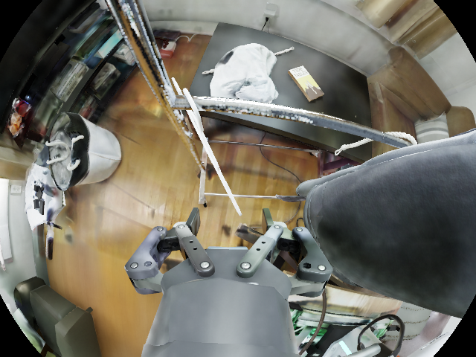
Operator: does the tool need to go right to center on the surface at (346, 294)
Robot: Yes
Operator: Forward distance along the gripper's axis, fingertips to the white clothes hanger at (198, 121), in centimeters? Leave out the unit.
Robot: 7.9
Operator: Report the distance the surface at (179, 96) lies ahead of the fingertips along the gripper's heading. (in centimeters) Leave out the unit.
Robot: 7.1
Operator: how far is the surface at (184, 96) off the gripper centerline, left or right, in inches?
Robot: 2.7 to the left
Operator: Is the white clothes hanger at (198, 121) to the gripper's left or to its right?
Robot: left
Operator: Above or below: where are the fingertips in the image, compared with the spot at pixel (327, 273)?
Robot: Above
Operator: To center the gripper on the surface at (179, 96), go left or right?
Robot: left
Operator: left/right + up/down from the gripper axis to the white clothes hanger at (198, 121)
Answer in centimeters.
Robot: 4.8 to the left / 10.1 up
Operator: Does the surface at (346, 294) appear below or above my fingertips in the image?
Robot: Below
